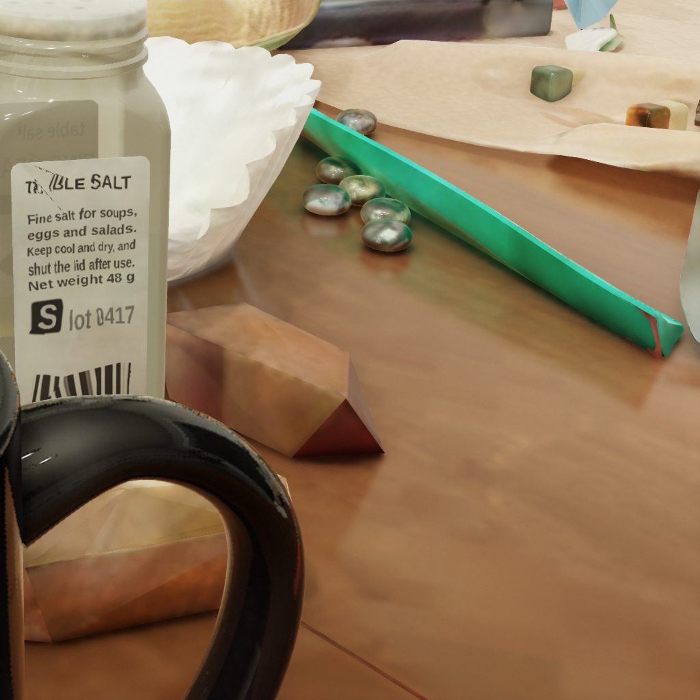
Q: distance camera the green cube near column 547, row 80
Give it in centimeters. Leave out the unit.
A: 66.3
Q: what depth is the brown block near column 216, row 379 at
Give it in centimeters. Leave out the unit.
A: 38.2
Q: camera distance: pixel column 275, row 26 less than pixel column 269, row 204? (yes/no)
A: no
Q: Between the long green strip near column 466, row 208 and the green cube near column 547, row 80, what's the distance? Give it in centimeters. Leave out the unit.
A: 18.6
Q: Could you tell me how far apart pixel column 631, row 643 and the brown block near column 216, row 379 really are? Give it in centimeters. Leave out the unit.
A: 12.3
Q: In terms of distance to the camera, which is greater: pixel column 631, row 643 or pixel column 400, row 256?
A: pixel column 400, row 256
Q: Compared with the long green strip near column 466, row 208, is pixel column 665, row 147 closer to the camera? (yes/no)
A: no
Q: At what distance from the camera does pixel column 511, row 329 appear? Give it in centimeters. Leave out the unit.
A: 45.5
